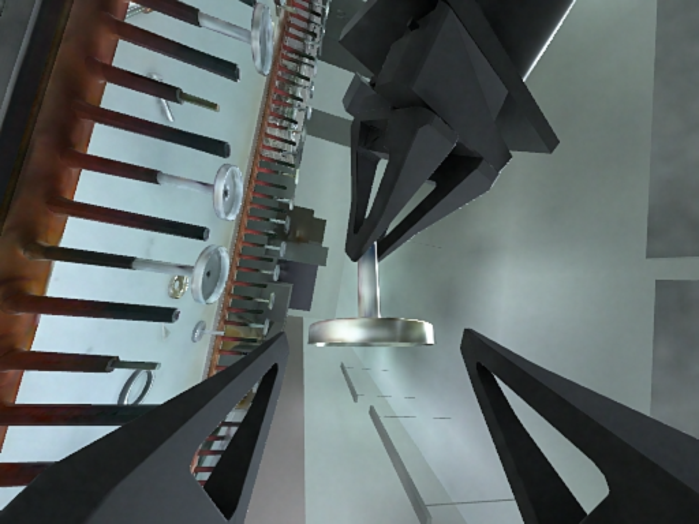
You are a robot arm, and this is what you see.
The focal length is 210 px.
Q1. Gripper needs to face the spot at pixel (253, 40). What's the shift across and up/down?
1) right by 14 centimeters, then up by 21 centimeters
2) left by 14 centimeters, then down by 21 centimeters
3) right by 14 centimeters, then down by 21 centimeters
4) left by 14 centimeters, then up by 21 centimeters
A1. 4

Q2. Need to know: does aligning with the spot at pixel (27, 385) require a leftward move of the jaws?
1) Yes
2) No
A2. 1

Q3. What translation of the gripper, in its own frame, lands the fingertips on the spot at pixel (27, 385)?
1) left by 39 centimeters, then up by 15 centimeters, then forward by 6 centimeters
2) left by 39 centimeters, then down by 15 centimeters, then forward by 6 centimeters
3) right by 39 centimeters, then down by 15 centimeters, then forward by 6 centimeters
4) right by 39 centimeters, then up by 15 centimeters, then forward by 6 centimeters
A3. 2

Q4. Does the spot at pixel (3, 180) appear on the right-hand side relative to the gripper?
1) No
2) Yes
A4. 1

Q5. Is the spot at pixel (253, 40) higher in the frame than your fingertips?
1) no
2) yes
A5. 2

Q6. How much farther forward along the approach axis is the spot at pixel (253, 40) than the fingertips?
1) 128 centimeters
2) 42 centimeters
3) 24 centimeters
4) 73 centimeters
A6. 3

